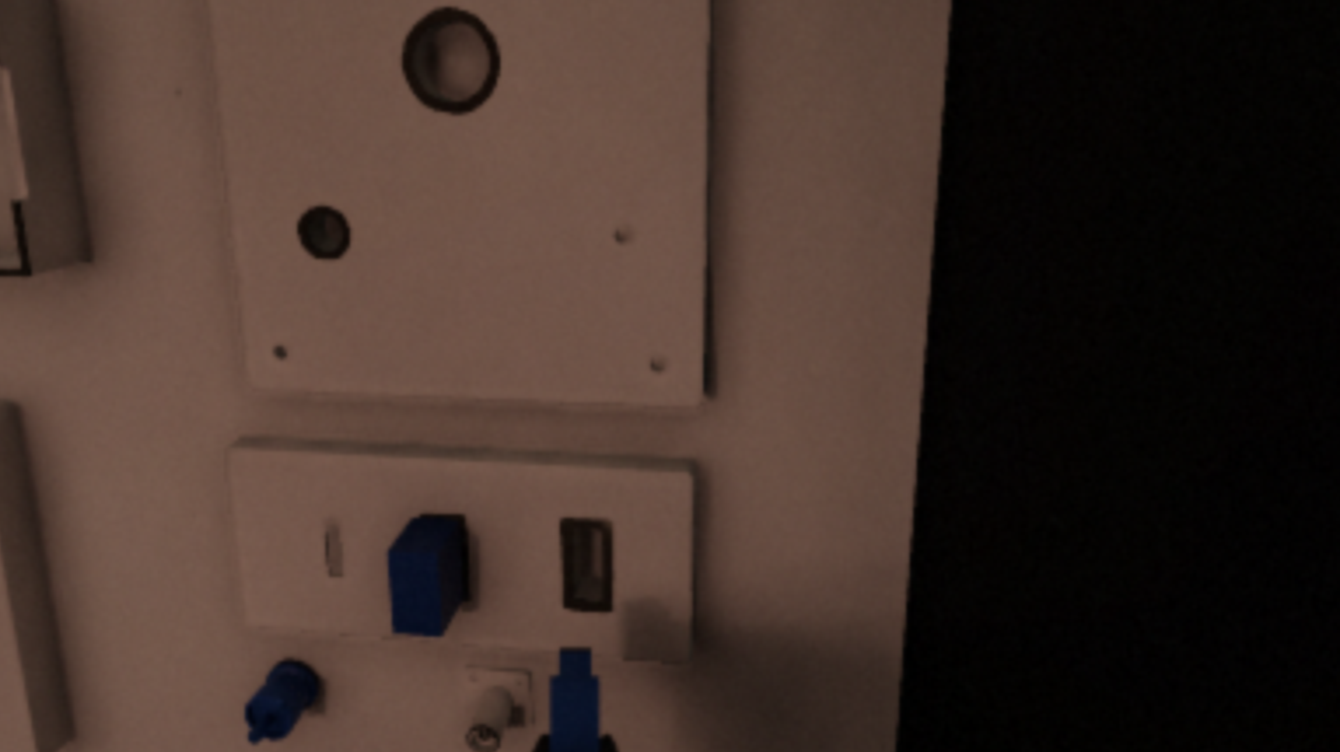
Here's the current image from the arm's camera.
Query: Compare the depth of the blue block near (425, 547) and the small blue block near (575, 725); which is closer to the camera?
Result: The small blue block.
Query: What is the true length of the blue block near (425, 547), not its size in pixels?
Result: ~2.6 centimeters.
